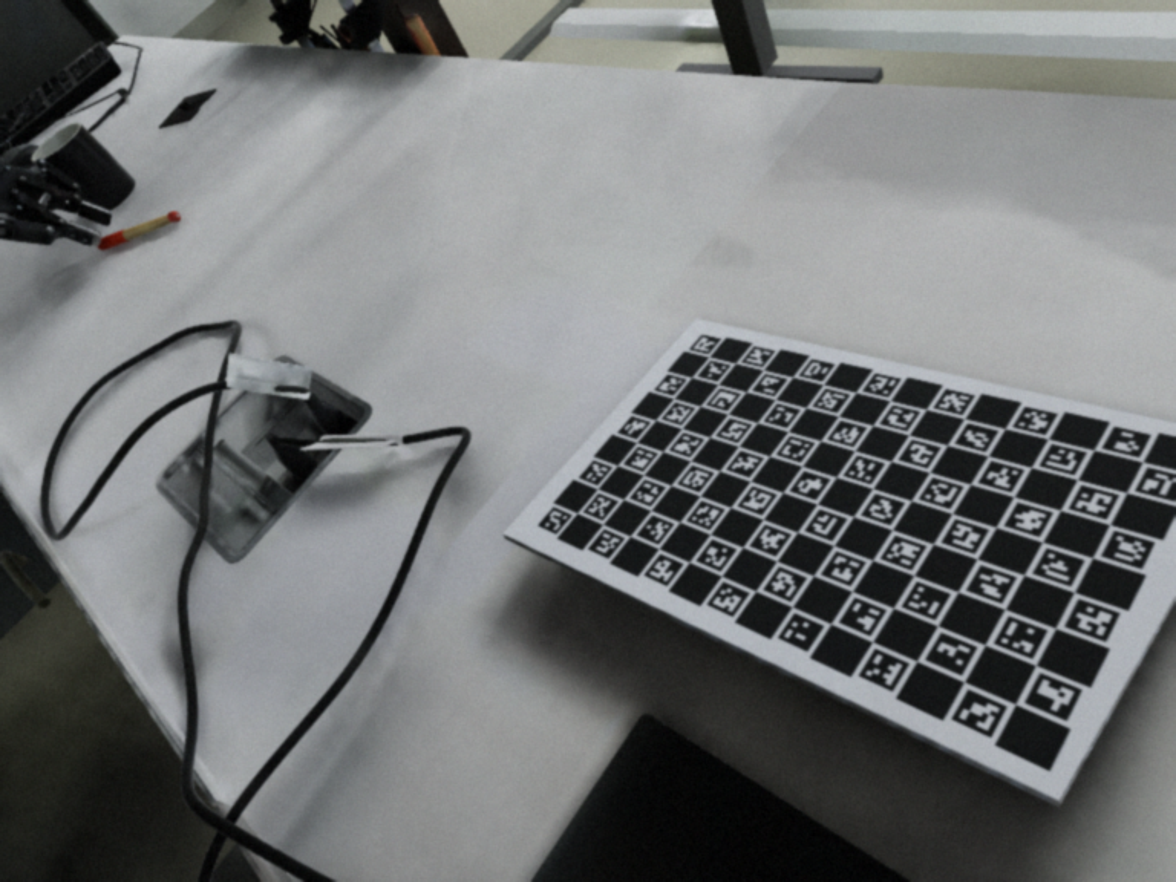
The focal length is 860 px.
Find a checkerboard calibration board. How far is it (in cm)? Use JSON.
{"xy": [888, 605], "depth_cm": 39.3}
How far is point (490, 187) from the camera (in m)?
0.821
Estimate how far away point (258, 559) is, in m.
0.630
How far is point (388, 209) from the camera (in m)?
0.878
